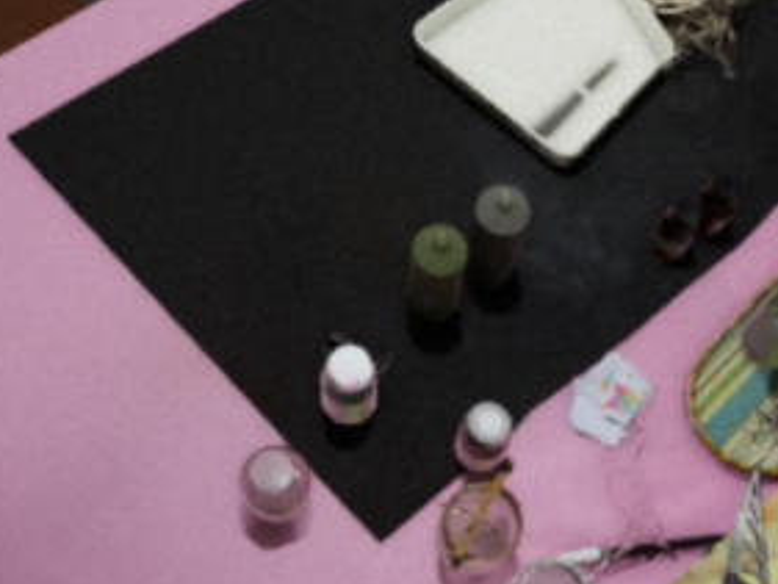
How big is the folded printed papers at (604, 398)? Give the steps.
Physical size: about 6.7 cm
Opposite edges: (581, 434), (628, 362)
Size in the image = sqrt((628 - 581)^2 + (434 - 362)^2) = 86 px
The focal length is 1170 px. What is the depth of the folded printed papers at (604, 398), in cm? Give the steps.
Depth = focal length * physical size / size in the image = 1170 * 6.7 / 86 = 91.2 cm
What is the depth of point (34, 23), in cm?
115.6
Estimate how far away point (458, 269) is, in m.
0.767
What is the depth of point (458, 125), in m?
0.901
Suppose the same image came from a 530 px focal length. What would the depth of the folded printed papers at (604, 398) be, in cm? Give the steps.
Depth = focal length * physical size / size in the image = 530 * 6.7 / 86 = 41.3 cm
